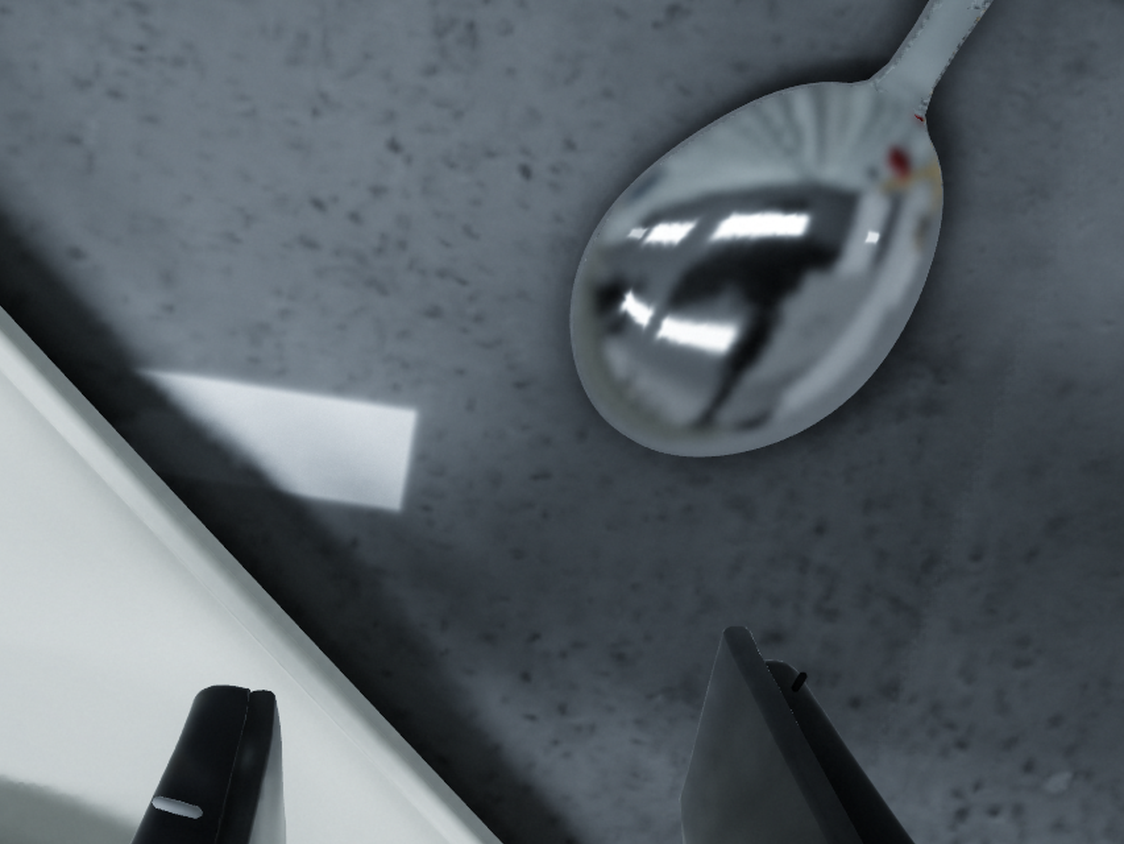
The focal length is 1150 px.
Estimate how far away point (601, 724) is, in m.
0.165
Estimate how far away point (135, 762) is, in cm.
16.7
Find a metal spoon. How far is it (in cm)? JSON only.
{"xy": [837, 198], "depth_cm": 12.3}
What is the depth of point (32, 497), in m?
0.155
